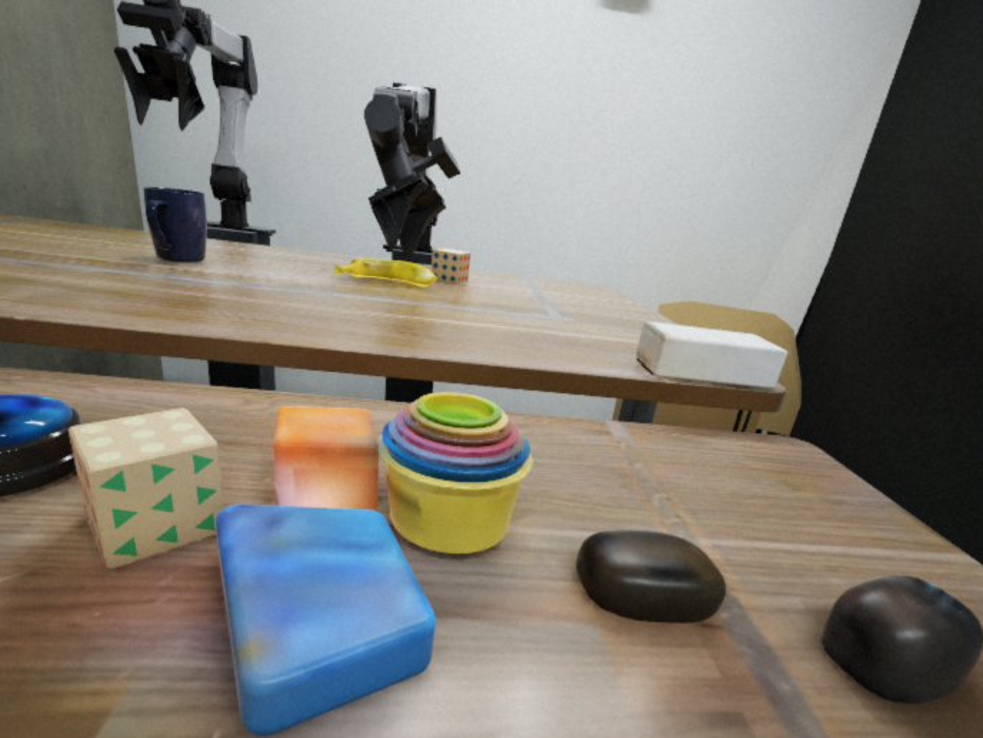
- How broad is the cup at [170, 220] (inches)?
- 3.5in
- Measure the black rounded block at [636, 559] for me, longest side. Answer in inches.
- 3.1in
- I'd like to know the width of the blue block at [349, 612]. Answer in inches.
- 3.1in
- Grasp planning: width of the black rounded block at [636, 559] (inches)?
- 2.0in
- which one is more distant the blue block at [349, 612] or the cup at [170, 220]
- the cup
- What's the camera depth reading for the black rounded block at [636, 559] (inches)?
- 10.8in
